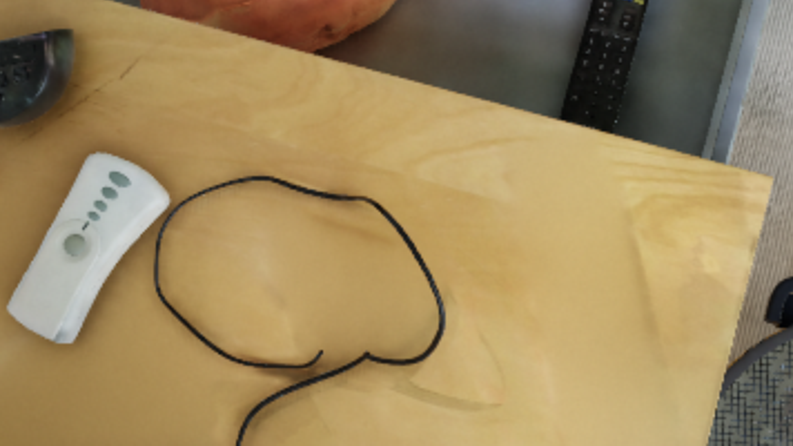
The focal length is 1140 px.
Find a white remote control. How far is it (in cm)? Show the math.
Position in the image: (54, 304)
Endpoints: (26, 326), (137, 167)
Size in pixels = sqrt((137 - 26)^2 + (326 - 167)^2) = 194 px
Real size ≈ 13.0 cm
Depth = focal length * real size / size in pixels = 1140 * 13.0 / 194 = 76.4 cm
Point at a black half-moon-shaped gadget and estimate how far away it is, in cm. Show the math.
Position in the image: (5, 79)
Endpoints: (23, 35), (23, 124)
Size in pixels = 124 - 35 = 89 px
Real size ≈ 6.3 cm
Depth = focal length * real size / size in pixels = 1140 * 6.3 / 89 = 80.7 cm
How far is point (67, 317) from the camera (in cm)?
77.1
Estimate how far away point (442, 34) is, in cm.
105.2
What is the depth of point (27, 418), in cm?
78.9
